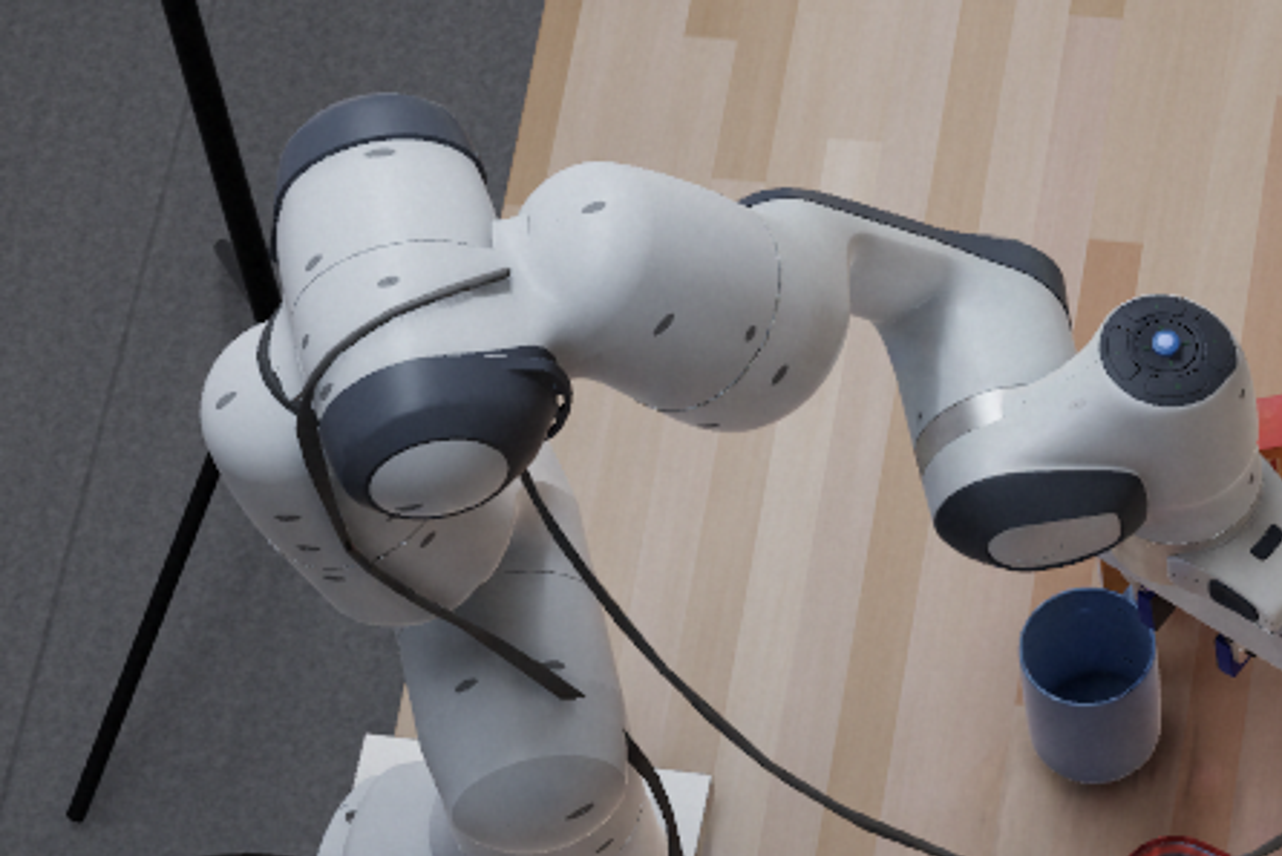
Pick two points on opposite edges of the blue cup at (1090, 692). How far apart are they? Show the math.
True span ≈ 11.6 cm
Endpoints: (1086, 588), (1095, 783)
Span in pixels = √((1095 − 1086)² + (783 − 588)²) = 195 px
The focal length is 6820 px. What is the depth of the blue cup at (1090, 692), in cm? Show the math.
Distance = focal length × true span / span in pixels = 6820 × 11.6 / 195 = 405.7 cm
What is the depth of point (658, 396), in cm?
334.7
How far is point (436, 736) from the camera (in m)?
3.547
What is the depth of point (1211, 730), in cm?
395.3
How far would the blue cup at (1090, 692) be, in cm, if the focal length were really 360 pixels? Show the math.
Distance = focal length × true span / span in pixels = 360 × 11.6 / 195 = 21.4 cm
